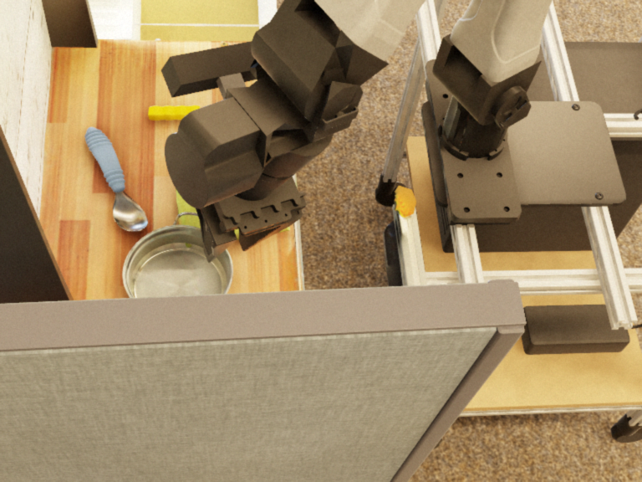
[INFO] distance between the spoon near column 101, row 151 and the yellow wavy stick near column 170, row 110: 0.09 m
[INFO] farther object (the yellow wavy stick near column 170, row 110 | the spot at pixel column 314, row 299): the yellow wavy stick near column 170, row 110
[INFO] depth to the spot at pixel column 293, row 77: 0.65 m
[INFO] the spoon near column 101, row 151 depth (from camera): 0.94 m
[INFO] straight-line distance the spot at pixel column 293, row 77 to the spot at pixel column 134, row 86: 0.39 m
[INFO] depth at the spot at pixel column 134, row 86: 1.00 m
